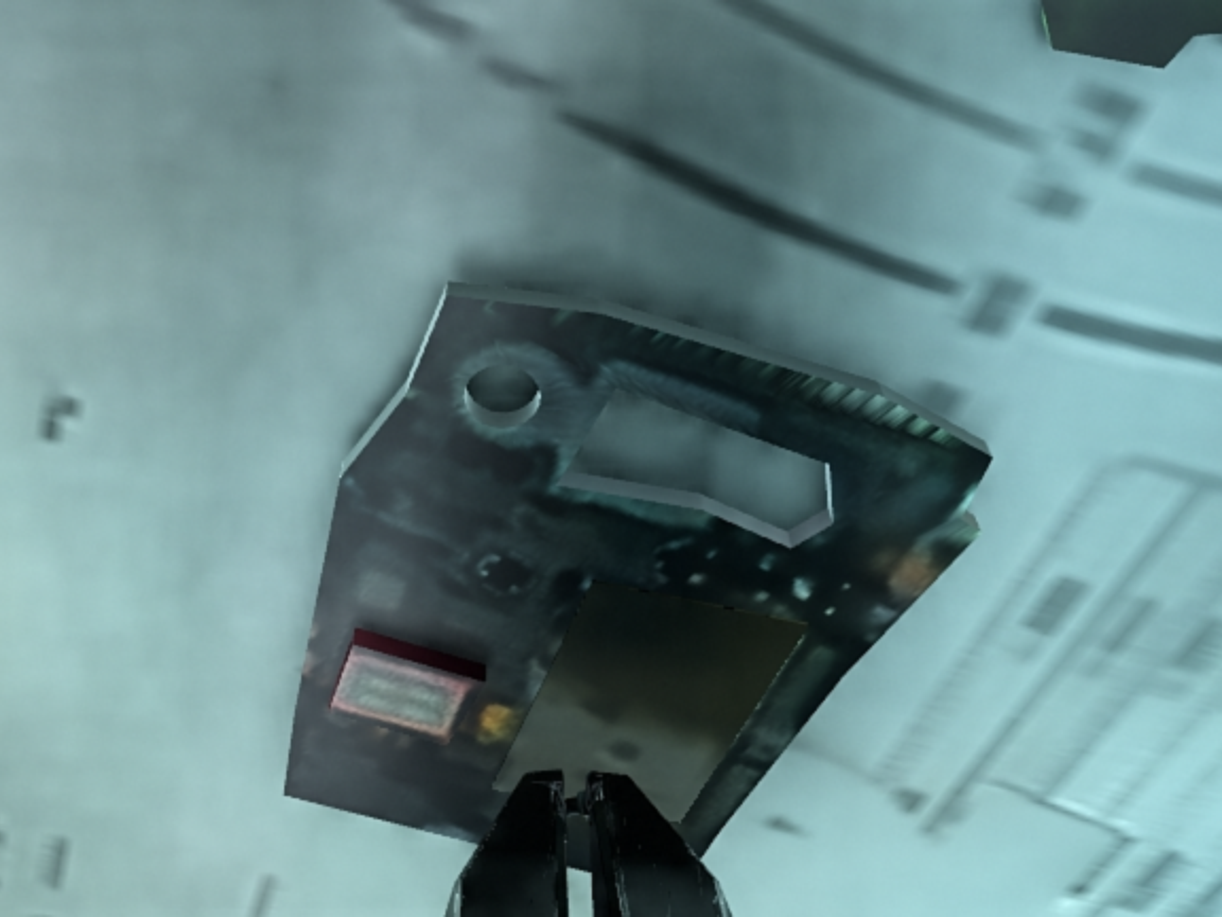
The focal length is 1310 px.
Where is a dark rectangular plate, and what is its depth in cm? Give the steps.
Position in the image: (690, 648)
Opposite edges: (331, 519), (865, 653)
Apparent span = √((865 - 331)² + (653 - 519)²) = 551 px
Actual span ≈ 5.4 cm
Depth = focal length × actual span / apparent span = 1310 × 5.4 / 551 = 12.8 cm
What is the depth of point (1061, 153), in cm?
10.2
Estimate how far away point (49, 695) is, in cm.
13.9
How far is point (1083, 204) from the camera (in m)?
0.10
